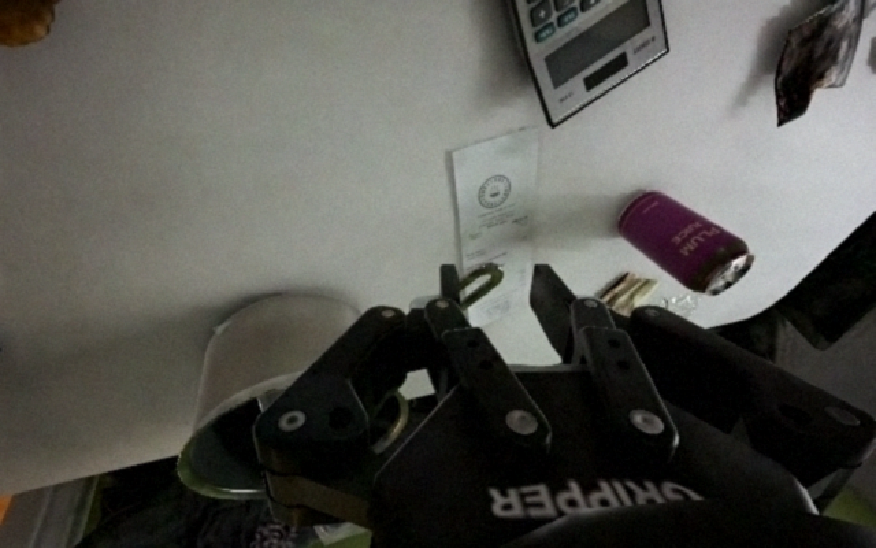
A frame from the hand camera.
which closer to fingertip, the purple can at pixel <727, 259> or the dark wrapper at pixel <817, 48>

purple can

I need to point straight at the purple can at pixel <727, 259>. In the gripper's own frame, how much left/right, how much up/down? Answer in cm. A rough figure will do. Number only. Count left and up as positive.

-25, -5

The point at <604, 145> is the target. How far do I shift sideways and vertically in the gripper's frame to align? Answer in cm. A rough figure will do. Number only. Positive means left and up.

-14, 4

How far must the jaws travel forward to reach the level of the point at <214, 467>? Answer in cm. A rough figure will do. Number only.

5

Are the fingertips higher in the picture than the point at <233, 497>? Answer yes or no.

Yes

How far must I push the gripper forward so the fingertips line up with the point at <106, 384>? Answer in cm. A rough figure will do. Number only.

10

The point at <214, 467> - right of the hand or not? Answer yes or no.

No

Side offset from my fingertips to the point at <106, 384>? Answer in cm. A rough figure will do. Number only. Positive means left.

31

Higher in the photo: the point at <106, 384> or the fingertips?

The fingertips

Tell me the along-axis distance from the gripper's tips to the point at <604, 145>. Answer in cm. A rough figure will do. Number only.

21

